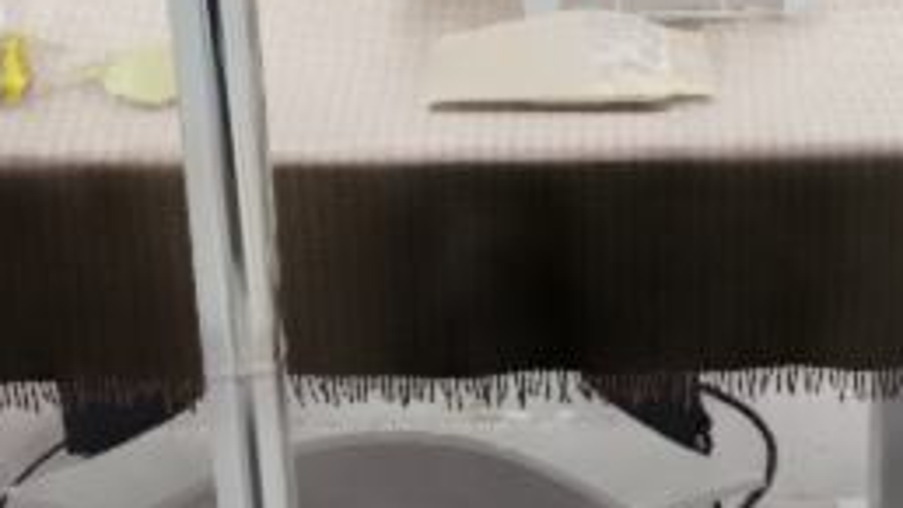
[request] What's the span of the beige bag at x=470, y=61 along its longest direction? Use meters. Tell me briefly.
[reply] About 0.19 m, I think.
